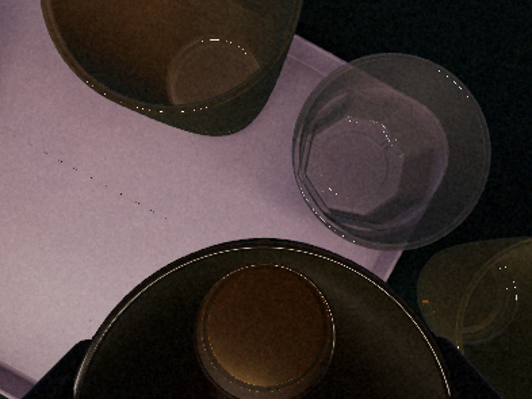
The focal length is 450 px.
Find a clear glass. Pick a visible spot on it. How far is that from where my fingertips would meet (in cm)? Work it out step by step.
Where the fingertips would meet: at (263, 362), depth ≈ 9.9 cm
Clear glass: at (368, 173), depth ≈ 27.3 cm
Forward = object depth − fingertip depth = 27.3 − 9.9 = 17.4 cm
Right of the fingertips ≈ 6.2 cm
Down from the fingertips ≈ -4.8 cm
Distance = √(forward² + right² + down²) = √(17.4² + 6.2² + (-4.8)²) = 19.1 cm
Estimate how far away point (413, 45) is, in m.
0.28
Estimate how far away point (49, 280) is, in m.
0.28
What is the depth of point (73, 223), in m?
0.28
